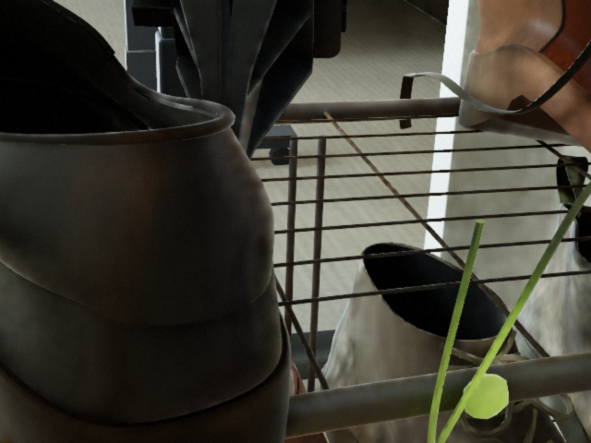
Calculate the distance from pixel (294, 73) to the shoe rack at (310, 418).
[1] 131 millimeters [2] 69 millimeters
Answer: 1
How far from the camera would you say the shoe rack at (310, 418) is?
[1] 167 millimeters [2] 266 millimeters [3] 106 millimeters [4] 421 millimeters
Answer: 2
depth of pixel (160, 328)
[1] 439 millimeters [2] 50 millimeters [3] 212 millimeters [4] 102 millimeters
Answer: 3
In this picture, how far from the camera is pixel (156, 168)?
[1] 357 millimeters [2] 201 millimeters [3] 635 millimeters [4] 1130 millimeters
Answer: 2
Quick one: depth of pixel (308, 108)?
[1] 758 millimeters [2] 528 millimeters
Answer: 2
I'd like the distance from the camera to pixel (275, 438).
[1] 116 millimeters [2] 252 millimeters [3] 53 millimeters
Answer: 2
